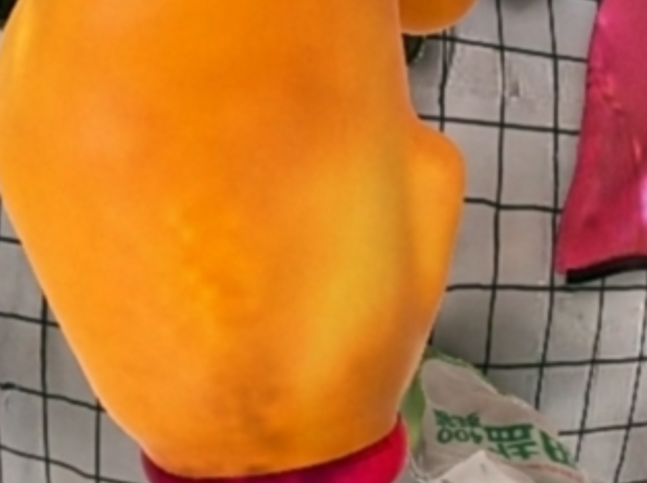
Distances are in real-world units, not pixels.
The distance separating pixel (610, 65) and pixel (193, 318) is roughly 13 inches.
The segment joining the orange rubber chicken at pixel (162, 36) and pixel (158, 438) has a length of 2 inches.
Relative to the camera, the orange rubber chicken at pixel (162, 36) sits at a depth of 2 inches.
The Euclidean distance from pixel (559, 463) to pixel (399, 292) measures 7 inches.
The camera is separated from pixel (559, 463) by 8 inches.
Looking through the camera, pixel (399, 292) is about 3 inches away.
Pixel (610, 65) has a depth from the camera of 11 inches.
